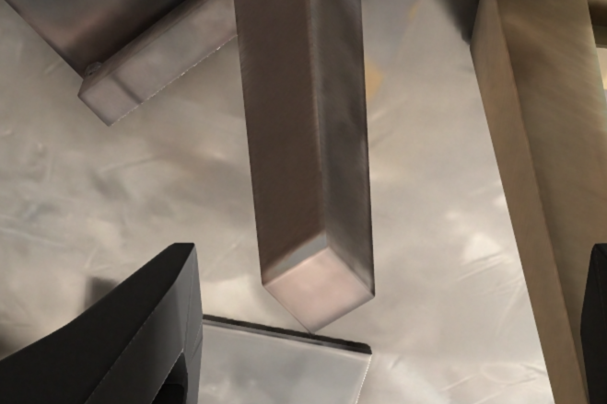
1. Is point (606, 229) to your left, gripper-wise?
No
2. Approach-axis distance from fingertips to point (606, 229), please.
112 millimetres
3. Determine whether point (204, 337) is within 700 millimetres of the end-effector fingertips.
Yes
